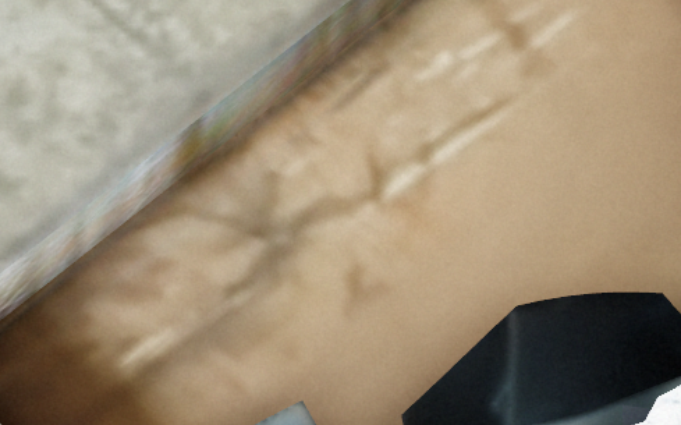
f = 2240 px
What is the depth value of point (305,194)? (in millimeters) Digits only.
423
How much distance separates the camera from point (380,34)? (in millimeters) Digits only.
442
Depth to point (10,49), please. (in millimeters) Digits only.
427
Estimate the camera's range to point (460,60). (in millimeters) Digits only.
438
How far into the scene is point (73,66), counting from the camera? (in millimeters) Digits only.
424
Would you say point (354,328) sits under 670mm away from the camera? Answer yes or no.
yes
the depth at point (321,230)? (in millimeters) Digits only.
419
